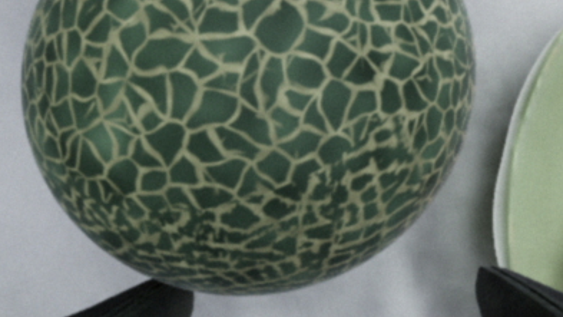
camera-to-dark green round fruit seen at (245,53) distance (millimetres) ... 87
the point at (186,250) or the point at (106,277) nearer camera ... point at (186,250)
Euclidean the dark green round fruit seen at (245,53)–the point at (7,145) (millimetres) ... 144
